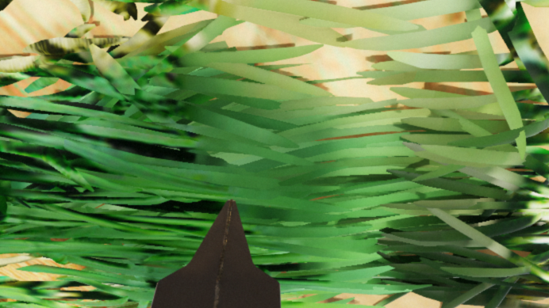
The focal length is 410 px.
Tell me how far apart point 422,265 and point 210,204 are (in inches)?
4.37

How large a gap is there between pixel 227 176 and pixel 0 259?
162 millimetres

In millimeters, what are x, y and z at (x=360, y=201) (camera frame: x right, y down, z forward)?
(41, 23, 198)

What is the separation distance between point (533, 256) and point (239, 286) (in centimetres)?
17.6

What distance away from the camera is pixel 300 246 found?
0.630ft

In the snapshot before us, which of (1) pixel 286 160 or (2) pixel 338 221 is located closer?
(1) pixel 286 160

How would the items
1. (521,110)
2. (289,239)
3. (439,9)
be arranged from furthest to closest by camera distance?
1. (289,239)
2. (521,110)
3. (439,9)

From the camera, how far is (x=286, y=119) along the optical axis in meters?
0.18

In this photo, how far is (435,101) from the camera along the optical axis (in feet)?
0.51

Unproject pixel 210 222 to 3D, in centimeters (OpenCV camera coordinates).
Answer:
(-3.1, 3.2, 19.5)

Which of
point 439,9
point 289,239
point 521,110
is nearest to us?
point 439,9

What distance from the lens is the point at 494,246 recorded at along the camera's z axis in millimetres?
192

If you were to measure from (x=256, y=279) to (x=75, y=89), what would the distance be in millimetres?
125

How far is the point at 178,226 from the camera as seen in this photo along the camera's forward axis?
19.4 centimetres

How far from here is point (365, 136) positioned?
182 millimetres

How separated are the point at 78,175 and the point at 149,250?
68 mm

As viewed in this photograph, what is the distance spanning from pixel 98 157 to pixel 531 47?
0.17 metres

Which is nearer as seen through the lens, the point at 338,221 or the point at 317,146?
the point at 317,146

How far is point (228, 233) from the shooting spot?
98 millimetres

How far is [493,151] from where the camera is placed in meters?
0.17

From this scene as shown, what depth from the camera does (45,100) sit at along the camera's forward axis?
16.6 centimetres

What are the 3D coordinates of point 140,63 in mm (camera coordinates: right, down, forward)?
(-55, -37, 163)

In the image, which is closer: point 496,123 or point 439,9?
point 439,9
